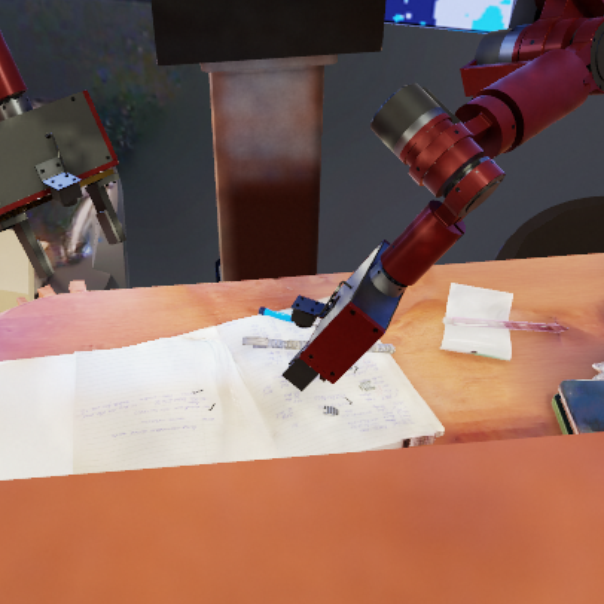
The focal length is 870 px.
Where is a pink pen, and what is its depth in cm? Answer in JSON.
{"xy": [518, 326], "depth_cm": 104.1}
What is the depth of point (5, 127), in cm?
85.7
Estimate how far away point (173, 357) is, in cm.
100.1
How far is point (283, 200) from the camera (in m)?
1.244
